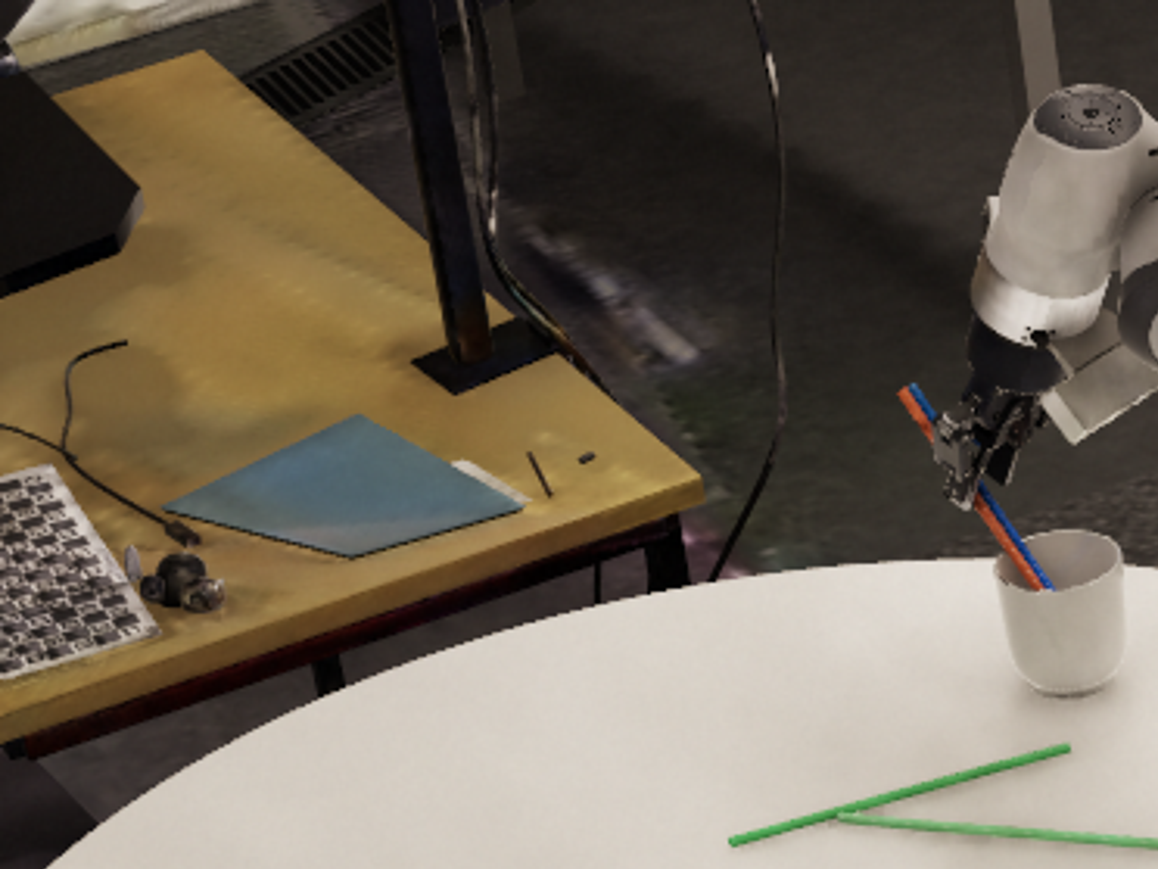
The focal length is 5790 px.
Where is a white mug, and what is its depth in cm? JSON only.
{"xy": [1056, 646], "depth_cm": 406.0}
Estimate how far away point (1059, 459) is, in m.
6.075
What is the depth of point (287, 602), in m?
4.401
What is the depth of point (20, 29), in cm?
559.8
